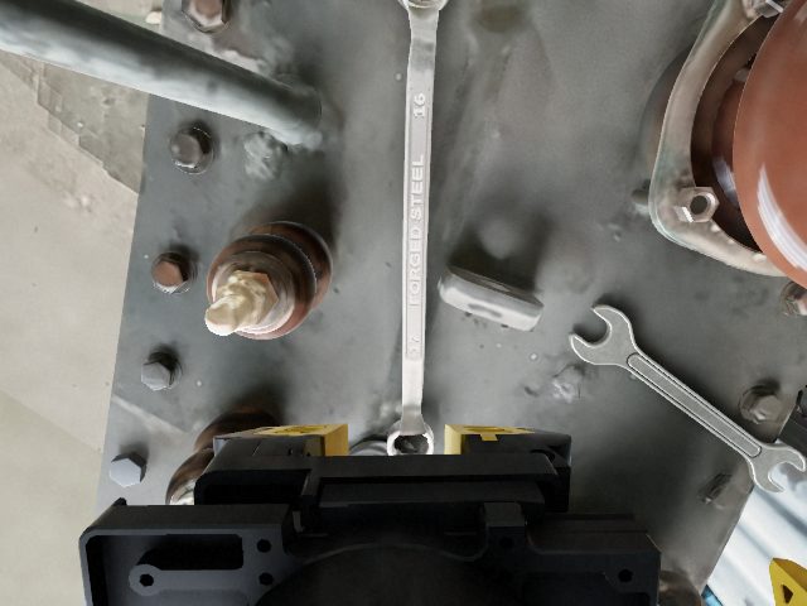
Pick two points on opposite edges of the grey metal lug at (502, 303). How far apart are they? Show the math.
Actual size ≈ 5.6 cm
Edges: (438, 281), (539, 316)
Size in the image = √((539 − 438)² + (316 − 281)²) = 107 px
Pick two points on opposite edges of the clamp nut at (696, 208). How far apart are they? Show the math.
Actual size ≈ 1.5 cm
Edges: (696, 186), (696, 221)
Size in the image = 221 − 186 = 35 px
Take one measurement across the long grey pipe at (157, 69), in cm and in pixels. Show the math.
Actual size ≈ 2.2 cm
Edges: (149, 93), (168, 38)
Size in the image = √((168 − 149)² + (93 − 38)²) = 58 px
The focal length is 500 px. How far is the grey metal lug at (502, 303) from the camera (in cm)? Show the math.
Depth = focal length × actual size ÷ size in the image = 500 × 5.6 ÷ 107 = 26.2 cm
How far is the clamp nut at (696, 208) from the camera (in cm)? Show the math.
Depth = focal length × actual size ÷ size in the image = 500 × 1.5 ÷ 35 = 21.4 cm
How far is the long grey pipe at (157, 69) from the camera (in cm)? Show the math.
Depth = focal length × actual size ÷ size in the image = 500 × 2.2 ÷ 58 = 19.0 cm
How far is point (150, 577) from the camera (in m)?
0.086
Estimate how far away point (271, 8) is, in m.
0.246
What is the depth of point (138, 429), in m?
0.302
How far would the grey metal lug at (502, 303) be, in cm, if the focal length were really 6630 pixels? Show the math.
Depth = focal length × actual size ÷ size in the image = 6630 × 5.6 ÷ 107 = 347.0 cm
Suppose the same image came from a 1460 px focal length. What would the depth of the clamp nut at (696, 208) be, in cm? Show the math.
Depth = focal length × actual size ÷ size in the image = 1460 × 1.5 ÷ 35 = 62.6 cm
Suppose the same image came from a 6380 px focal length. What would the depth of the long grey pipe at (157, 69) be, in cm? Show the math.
Depth = focal length × actual size ÷ size in the image = 6380 × 2.2 ÷ 58 = 242.0 cm
